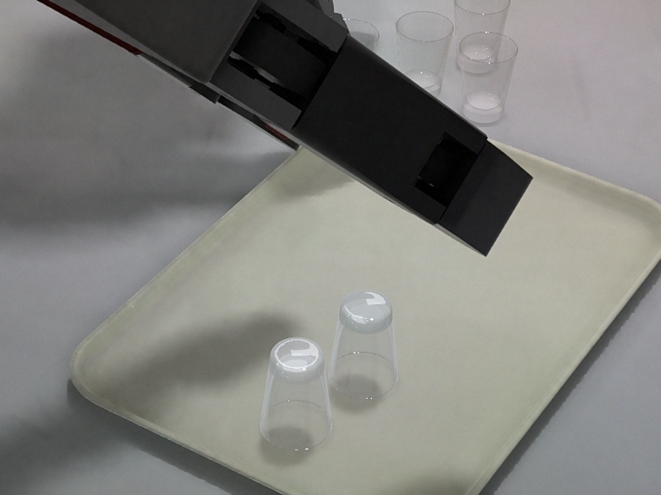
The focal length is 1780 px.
Q1. Where along the depth axis is the point at [460, 446], counting from the camera?
A1. 814mm

Q2. Where along the depth axis is the clear shot glass at [353, 371], counting from the camera?
A2. 827mm

Q3. From the camera's point of view, which is nearer: the point at [322, 208] or the point at [401, 484]?
A3. The point at [401, 484]

Q4. Say the depth of the point at [282, 72].
A4. 615mm

Q5. which is nearer, the point at [548, 337] or the point at [408, 139]
A5. The point at [408, 139]

Q6. i need the depth for the point at [333, 137]
A6. 637mm

Q7. The clear shot glass at [353, 371] and the point at [408, 139]: distance?
A7. 194mm

